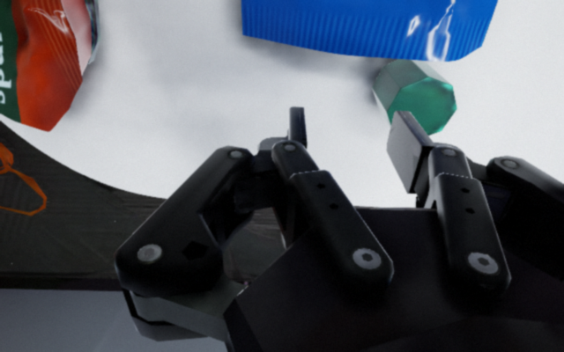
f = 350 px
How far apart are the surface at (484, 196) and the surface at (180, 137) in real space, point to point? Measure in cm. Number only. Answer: 21.0
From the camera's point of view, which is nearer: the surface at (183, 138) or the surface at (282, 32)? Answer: surface at (282, 32)
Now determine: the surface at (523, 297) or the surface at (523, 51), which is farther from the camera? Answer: surface at (523, 51)
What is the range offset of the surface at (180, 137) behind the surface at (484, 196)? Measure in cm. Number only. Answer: 16.2
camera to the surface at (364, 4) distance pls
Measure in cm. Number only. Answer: 17.0
